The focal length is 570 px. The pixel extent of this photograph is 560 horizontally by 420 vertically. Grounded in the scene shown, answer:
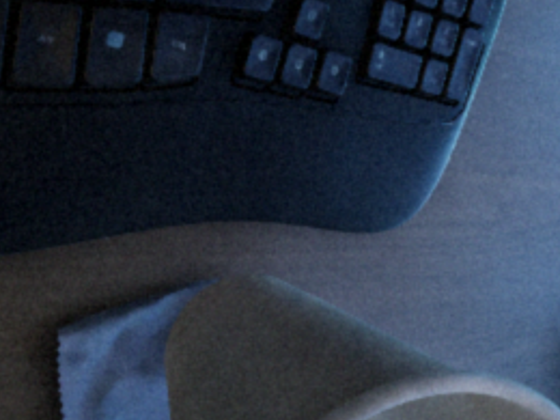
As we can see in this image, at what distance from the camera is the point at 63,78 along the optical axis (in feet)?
0.628

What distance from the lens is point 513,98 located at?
0.405 m

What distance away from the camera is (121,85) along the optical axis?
206mm

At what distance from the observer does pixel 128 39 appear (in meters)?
0.198

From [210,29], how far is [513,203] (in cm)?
28.9

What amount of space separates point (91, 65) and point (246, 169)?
8.8 cm

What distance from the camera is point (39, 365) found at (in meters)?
0.245

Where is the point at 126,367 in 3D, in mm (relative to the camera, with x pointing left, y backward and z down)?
(71, -260, 70)

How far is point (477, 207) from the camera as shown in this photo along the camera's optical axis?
1.324 ft

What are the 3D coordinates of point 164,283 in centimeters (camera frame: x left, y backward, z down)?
(5.7, -27.3, 3.3)

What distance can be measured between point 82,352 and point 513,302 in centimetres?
32.7

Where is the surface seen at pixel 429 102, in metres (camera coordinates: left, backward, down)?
(-0.077, -0.306, -0.059)

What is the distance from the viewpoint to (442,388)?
107 millimetres

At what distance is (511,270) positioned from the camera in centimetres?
44.0

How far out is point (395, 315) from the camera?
0.375 m

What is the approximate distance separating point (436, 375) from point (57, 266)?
0.598 ft
